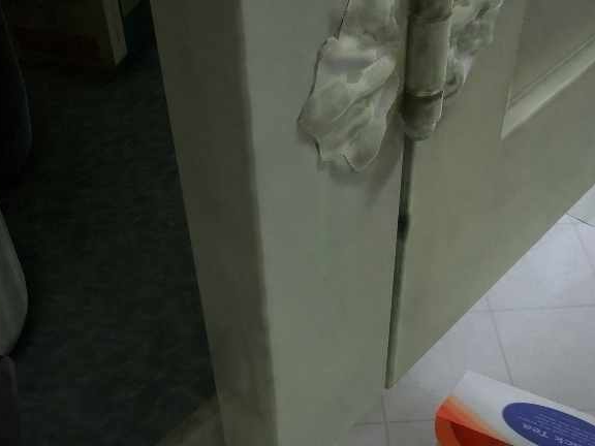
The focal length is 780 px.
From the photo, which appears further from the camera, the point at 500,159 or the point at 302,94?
the point at 500,159

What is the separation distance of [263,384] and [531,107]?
4.29 inches

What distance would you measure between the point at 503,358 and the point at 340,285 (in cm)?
52.0

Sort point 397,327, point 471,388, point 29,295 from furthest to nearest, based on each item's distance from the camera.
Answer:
point 471,388 → point 29,295 → point 397,327

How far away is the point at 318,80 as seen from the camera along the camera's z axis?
13.3 centimetres

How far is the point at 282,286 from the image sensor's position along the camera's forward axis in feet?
0.52

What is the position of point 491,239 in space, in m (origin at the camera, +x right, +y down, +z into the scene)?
(0.060, 0.005, 0.239)

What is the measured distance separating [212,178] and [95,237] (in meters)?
0.12

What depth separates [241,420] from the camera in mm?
198

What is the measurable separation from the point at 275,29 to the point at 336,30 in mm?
16

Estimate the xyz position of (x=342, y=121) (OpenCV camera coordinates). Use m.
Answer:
(0.008, -0.019, 0.144)

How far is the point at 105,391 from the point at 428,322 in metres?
0.10

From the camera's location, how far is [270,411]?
0.595ft

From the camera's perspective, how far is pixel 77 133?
29.7 cm

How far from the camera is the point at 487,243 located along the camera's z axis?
238 mm

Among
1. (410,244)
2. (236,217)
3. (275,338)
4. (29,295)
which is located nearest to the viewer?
(236,217)

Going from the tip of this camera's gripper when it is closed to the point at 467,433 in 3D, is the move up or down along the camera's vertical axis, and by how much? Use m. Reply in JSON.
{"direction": "down", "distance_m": 0.085}

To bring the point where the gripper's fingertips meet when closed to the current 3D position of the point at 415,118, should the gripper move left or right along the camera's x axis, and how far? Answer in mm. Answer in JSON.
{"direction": "right", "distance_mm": 20}

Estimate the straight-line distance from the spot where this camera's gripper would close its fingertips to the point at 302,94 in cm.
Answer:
5.0

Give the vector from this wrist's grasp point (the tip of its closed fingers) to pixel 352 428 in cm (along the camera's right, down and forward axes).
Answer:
(4.0, 13.8, 49.8)

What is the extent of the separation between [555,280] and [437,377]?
165 mm

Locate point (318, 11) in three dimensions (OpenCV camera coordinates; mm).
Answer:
(3, -34, 125)

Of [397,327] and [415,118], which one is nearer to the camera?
[415,118]

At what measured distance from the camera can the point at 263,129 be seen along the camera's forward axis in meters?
0.13

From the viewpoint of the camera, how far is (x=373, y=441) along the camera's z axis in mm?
604

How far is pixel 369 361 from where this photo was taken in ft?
0.69

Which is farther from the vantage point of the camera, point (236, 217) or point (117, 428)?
point (117, 428)
